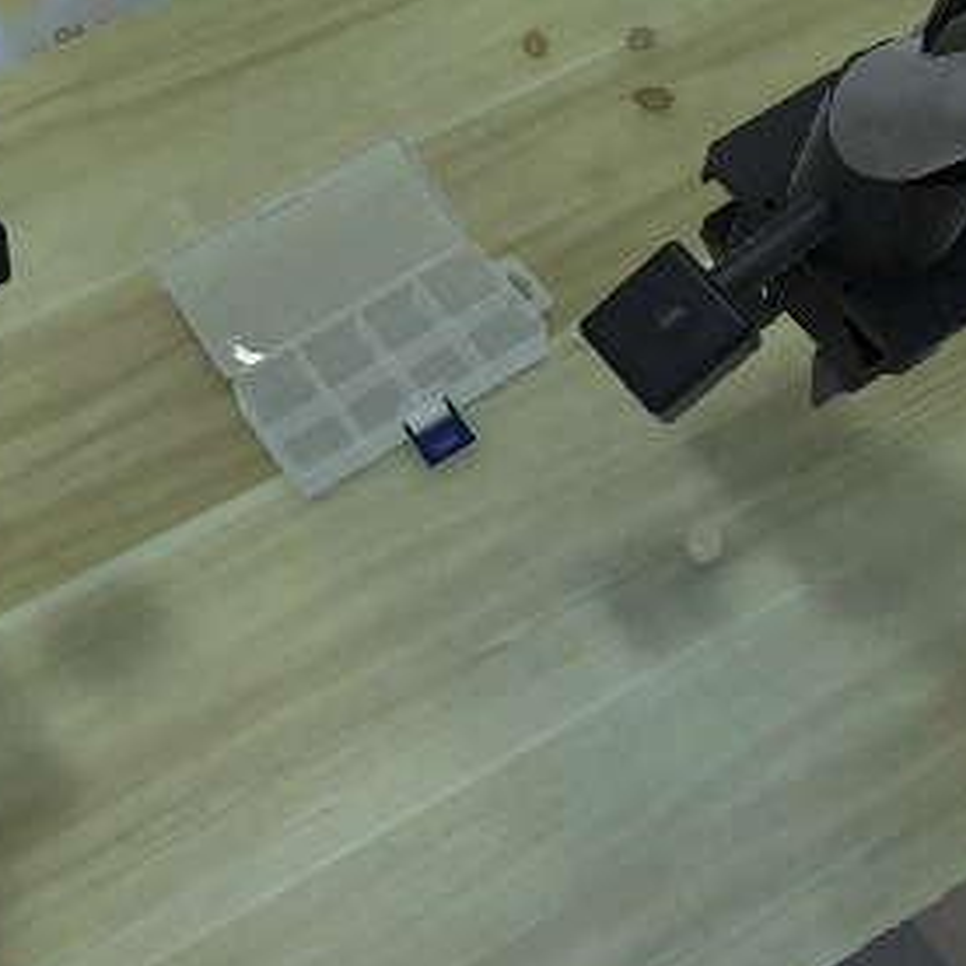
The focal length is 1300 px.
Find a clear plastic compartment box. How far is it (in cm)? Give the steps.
Pixel: (323, 281)
Endpoints: (238, 396), (482, 248)
Apparent size = √((482 - 238)² + (396 - 248)²) = 285 px
Real size ≈ 13.9 cm
Distance = focal length · real size / apparent size = 1300 · 13.9 / 285 = 63.4 cm
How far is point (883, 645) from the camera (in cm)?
56.5
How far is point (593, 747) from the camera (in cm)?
55.0
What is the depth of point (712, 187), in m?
0.663
